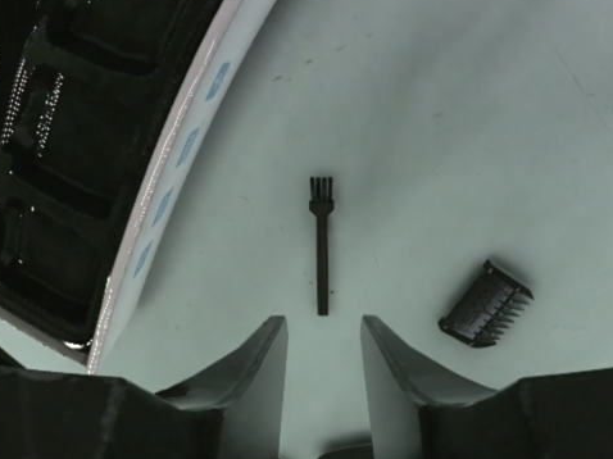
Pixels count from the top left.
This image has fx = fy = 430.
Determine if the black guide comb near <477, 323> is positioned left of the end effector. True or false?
false
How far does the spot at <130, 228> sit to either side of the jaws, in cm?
Maybe 7.3 cm to the left.
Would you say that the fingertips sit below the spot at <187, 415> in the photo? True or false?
False.
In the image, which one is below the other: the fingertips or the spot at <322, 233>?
The fingertips appear below the spot at <322, 233> in the image.
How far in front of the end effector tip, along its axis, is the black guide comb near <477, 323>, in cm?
It's 4.2 cm.
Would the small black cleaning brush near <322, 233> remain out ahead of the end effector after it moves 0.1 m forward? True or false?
false
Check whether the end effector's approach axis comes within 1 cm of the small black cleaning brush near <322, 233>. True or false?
false
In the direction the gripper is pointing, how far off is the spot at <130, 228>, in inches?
About 1.0 in.
